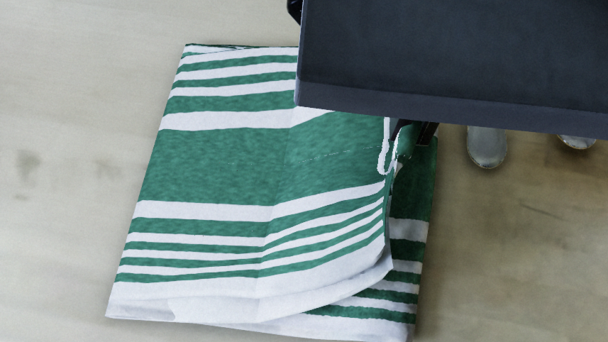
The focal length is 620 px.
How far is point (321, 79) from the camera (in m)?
0.11
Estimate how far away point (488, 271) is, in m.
0.32
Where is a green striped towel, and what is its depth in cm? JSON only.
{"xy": [321, 240], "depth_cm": 29.5}
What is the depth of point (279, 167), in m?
0.34
